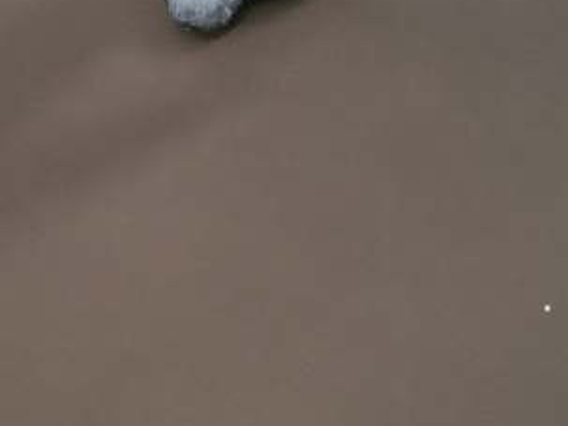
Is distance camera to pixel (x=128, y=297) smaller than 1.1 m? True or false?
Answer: false
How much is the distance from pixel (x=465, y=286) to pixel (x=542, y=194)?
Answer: roughly 0.07 m
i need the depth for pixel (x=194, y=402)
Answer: roughly 1.58 m
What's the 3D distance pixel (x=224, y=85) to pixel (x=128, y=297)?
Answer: roughly 0.15 m
